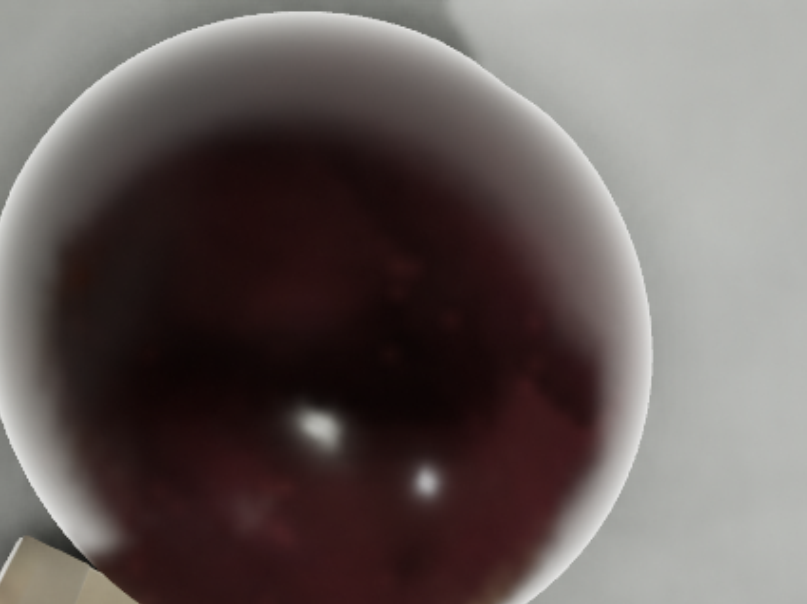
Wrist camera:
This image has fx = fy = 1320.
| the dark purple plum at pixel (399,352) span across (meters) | 0.050 |
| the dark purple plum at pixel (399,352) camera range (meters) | 0.085 |
